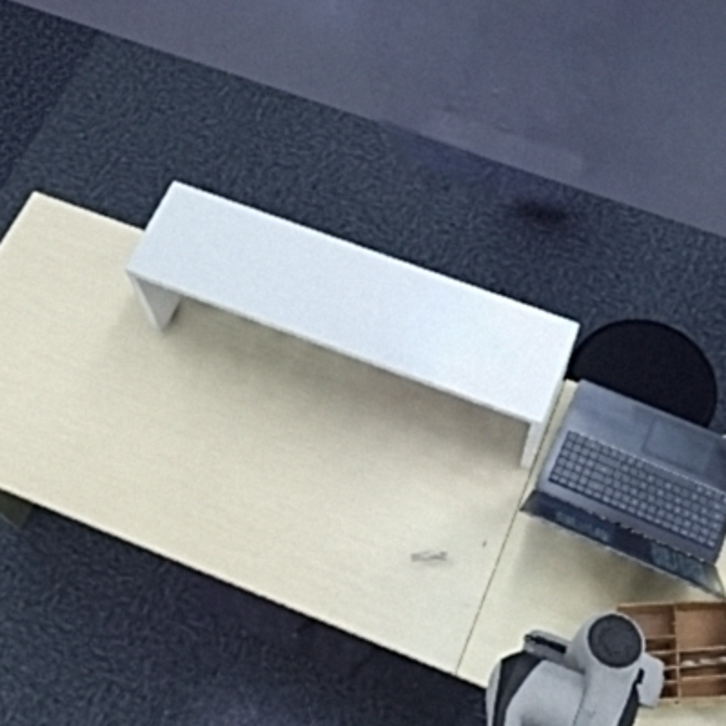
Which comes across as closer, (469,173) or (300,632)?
(300,632)

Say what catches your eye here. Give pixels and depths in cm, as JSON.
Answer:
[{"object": "gray laptop", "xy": [637, 483], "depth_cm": 201.7}, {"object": "white rectangular structure", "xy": [245, 264], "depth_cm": 197.0}]

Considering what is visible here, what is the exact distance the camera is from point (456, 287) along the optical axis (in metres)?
1.933

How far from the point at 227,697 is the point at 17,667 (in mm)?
523

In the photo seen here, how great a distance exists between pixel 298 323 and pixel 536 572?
625 millimetres

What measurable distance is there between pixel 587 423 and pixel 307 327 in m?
0.581

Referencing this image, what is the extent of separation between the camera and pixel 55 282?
2.265 metres

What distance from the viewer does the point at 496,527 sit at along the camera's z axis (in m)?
2.005

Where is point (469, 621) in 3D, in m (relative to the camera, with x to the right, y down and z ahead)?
(0.191, 0.464, 1.935)

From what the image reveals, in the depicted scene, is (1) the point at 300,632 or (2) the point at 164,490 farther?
(1) the point at 300,632

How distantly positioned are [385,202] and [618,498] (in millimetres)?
1434

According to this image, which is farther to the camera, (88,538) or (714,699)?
(88,538)

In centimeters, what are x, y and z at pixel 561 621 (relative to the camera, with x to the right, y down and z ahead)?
(35.6, 46.3, 192.7)

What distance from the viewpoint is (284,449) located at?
2.089m

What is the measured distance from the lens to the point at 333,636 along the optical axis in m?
2.659

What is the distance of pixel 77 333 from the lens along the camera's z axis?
221.3 cm

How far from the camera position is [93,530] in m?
2.799

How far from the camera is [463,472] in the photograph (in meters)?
2.052
